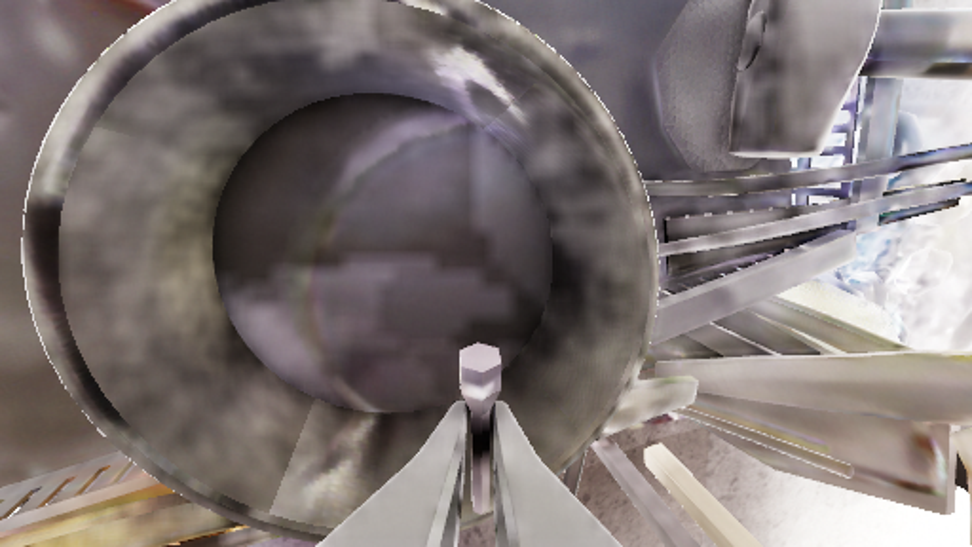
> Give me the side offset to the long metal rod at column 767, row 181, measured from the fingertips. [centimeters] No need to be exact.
Right 23 cm.
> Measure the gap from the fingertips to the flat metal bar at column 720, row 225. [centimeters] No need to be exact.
31 cm.
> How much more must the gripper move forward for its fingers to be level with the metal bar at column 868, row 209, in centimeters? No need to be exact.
22 cm.
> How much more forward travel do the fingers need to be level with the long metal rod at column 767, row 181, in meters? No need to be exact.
0.22 m.
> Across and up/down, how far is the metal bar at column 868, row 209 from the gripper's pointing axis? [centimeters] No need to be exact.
Right 32 cm, up 2 cm.
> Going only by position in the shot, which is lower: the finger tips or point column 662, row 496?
Point column 662, row 496.
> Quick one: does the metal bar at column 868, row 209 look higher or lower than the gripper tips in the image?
Higher.
